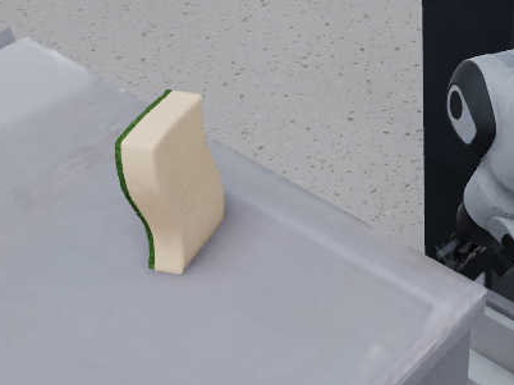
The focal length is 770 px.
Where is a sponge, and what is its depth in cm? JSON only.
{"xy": [152, 166], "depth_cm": 49.4}
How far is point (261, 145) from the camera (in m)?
2.123
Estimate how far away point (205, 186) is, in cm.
56.2
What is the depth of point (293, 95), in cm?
228.4
